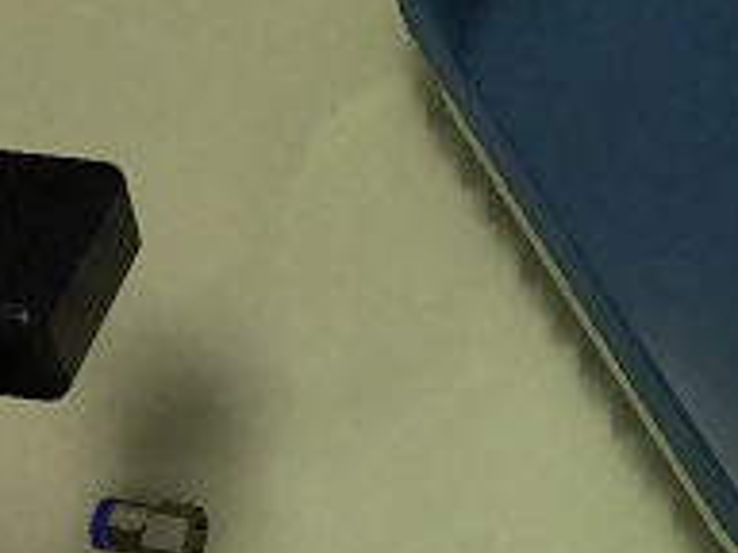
- What distance is the spot at pixel (48,328) from the camera at? Roughly is fine. Say it as you would aloud.
- twenty-two centimetres
- How far is the blue storage box at (605,59) located from the pipe connector at (182,547)? Roughly is fine. Say it as you would aloud.
- nineteen centimetres
- the spot at pixel (559,259) vs the spot at pixel (59,259), which is further away
- the spot at pixel (559,259)
- depth from camera for the blue storage box at (605,59)
Roughly is fine. Say it as you would aloud.
- forty centimetres
- Depth reading at the pipe connector at (182,547)? Roughly is fine. Say it as you would aloud.
- thirty-six centimetres
- Compute the depth of the spot at pixel (586,71) in camera coordinates. Roughly is fine. Say it as you would aloud.
- forty centimetres
- How far from the spot at pixel (59,259) is the spot at pixel (628,86)? Roughly is fine. Say it as you would aloud.
- twenty-two centimetres
